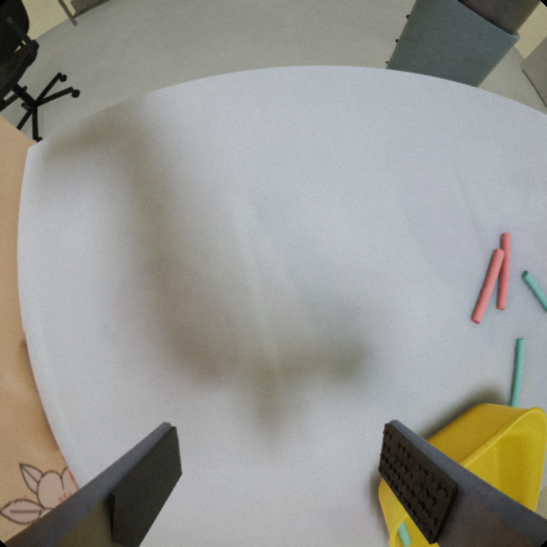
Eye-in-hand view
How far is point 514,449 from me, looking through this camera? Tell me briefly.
Point 514,449 sits about 13.9 cm away.

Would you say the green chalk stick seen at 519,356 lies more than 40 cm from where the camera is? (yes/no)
no

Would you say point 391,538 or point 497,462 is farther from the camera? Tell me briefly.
That's point 497,462.

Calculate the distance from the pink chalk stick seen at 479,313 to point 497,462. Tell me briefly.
About 18.9 cm.

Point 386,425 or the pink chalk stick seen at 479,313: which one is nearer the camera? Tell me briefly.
It's point 386,425.

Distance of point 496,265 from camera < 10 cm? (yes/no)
no

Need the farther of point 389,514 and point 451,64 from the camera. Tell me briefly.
I think point 451,64.

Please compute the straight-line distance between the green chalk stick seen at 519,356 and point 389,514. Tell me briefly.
Roughly 18.8 cm.

